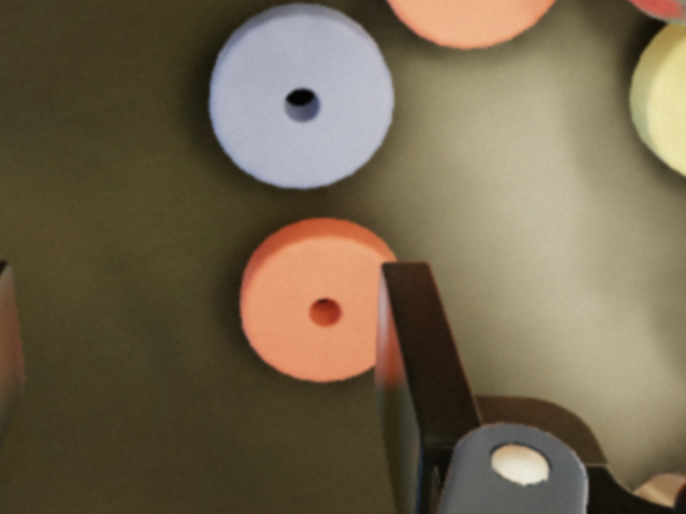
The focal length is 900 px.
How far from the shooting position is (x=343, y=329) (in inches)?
7.92

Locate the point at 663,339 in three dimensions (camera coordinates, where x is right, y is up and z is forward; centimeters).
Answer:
(7.6, -1.9, 22.4)

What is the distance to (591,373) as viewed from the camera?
0.227 m

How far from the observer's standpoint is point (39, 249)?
0.198 m

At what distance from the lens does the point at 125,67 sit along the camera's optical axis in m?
0.181

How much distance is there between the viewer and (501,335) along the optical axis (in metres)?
0.219

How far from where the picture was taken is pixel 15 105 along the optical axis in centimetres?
18.3

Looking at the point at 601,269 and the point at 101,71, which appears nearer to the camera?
the point at 101,71

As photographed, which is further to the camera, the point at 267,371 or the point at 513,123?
the point at 267,371

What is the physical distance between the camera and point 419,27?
0.562ft

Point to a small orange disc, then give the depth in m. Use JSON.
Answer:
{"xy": [271, 279], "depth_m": 0.194}

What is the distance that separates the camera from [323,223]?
7.75 inches

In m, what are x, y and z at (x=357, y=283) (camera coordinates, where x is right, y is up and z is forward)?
(0.003, -0.005, 0.196)

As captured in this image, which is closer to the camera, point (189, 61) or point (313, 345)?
point (189, 61)

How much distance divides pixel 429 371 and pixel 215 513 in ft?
0.501

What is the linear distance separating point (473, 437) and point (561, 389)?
14.8 centimetres

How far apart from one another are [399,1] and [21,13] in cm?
7.6

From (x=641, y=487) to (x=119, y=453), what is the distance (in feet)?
0.437

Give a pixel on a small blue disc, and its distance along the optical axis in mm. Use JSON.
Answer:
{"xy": [257, 69], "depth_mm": 172}
